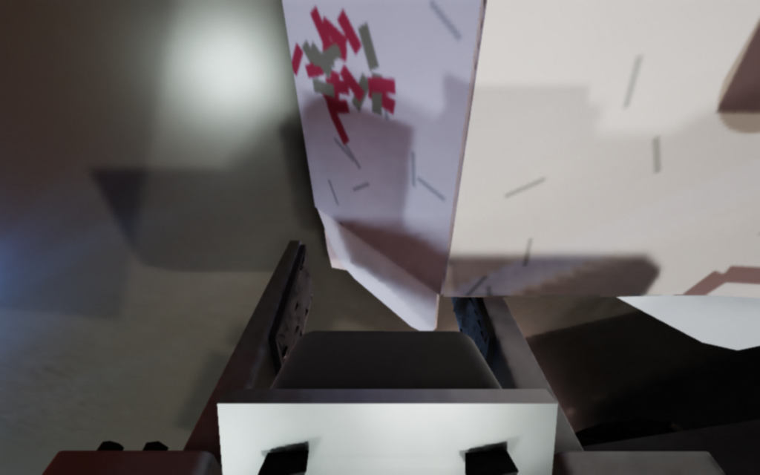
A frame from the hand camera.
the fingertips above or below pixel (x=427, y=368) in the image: above
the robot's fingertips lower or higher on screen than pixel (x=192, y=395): higher
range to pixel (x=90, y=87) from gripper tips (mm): 112
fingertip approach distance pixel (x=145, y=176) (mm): 16
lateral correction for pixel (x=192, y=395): left
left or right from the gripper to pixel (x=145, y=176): left
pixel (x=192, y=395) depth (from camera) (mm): 224
